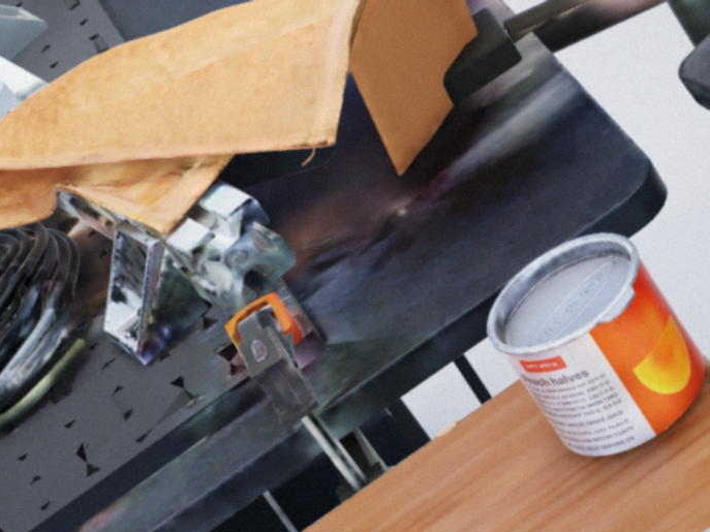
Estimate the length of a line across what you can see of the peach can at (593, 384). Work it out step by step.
Actual size ≈ 6.2 cm
Edge pixels: (545, 417), (681, 324)
Size in pixels = sqrt((681 - 545)^2 + (417 - 324)^2) = 165 px
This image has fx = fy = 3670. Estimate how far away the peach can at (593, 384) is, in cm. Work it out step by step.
Depth = focal length * actual size / size in pixels = 3670 * 6.2 / 165 = 137.9 cm
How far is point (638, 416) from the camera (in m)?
1.382
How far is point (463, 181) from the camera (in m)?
1.623
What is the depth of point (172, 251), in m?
1.623
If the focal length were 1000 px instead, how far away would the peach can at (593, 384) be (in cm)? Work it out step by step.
Depth = focal length * actual size / size in pixels = 1000 * 6.2 / 165 = 37.6 cm
